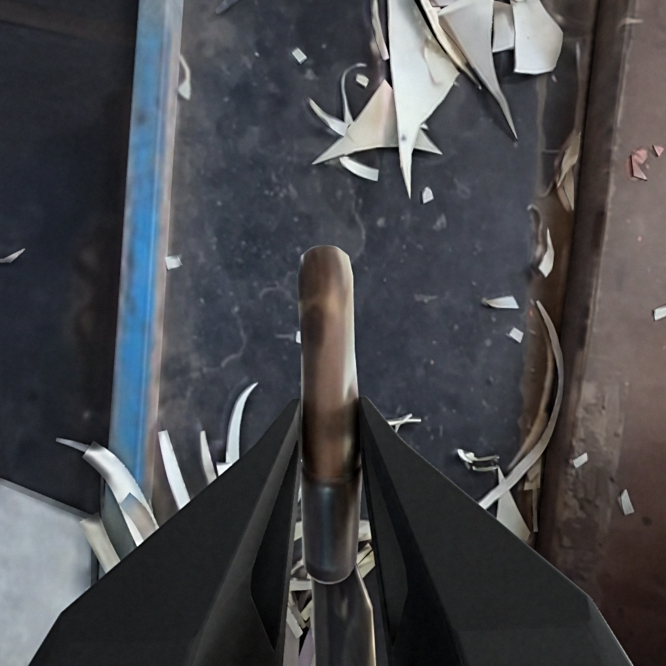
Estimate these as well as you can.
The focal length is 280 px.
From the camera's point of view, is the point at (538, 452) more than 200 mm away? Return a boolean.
True
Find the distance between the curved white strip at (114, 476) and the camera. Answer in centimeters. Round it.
It's about 22 cm away.
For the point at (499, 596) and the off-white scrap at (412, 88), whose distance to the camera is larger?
The off-white scrap at (412, 88) is more distant.
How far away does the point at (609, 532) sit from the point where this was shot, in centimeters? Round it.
22 cm, roughly.
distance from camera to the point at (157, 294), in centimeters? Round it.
It's roughly 24 cm from the lens.
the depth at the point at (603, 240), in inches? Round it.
Somewhere near 9 in.
